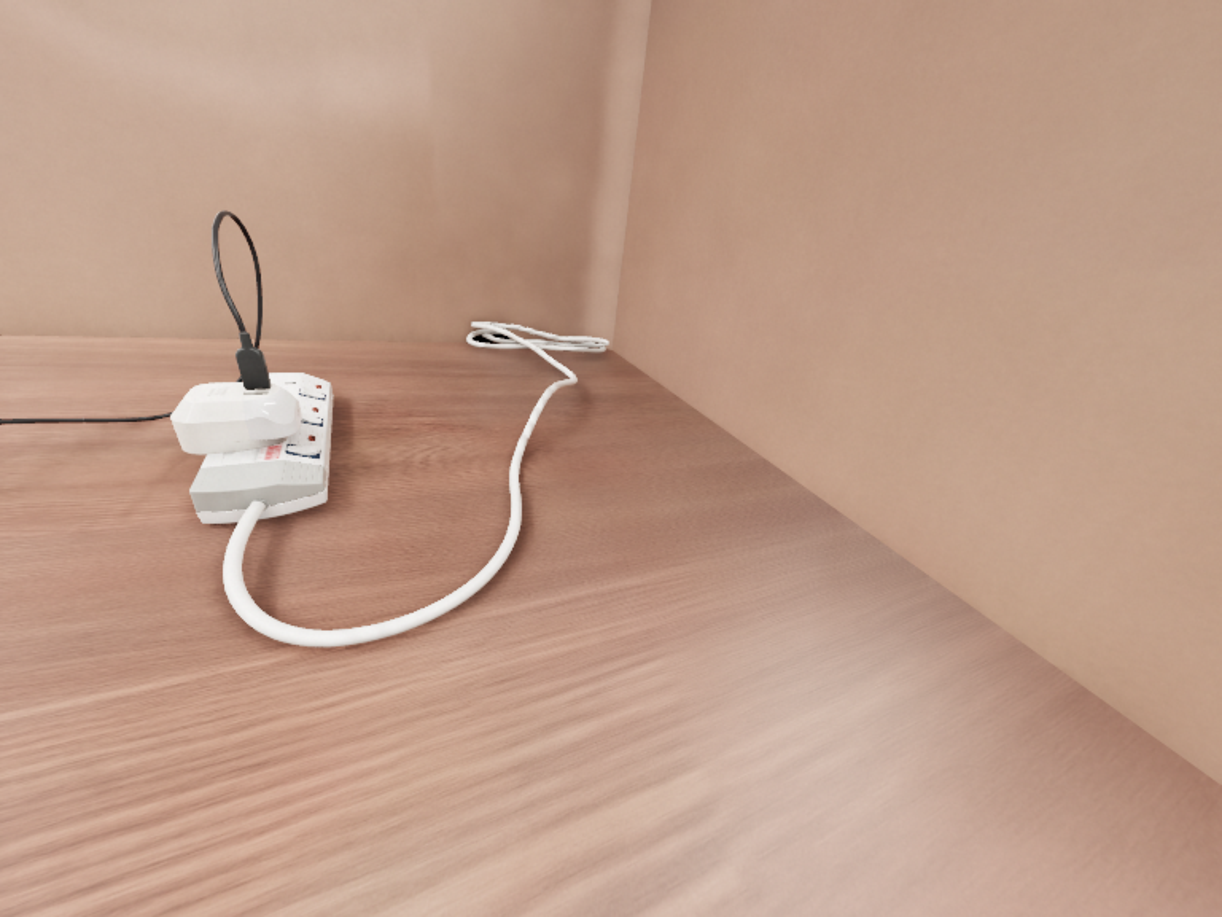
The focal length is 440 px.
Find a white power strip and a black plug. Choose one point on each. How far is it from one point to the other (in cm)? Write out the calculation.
White power strip: at (301, 472), depth ≈ 29.4 cm
Black plug: at (250, 376), depth ≈ 30.0 cm
Difference across the image ≈ 7.6 cm
Depth difference = 30.0 - 29.4 = 0.6 cm
Straight-line distance = sqrt(difference across the image^2 + depth difference^2) = sqrt(7.6^2 + 0.6^2) = 7.6 cm
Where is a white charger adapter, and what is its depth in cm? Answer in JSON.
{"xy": [247, 417], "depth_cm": 29.0}
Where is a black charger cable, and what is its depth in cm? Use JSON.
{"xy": [260, 301], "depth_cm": 37.7}
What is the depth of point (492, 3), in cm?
50.9
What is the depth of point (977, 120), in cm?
27.3
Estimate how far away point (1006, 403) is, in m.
0.27
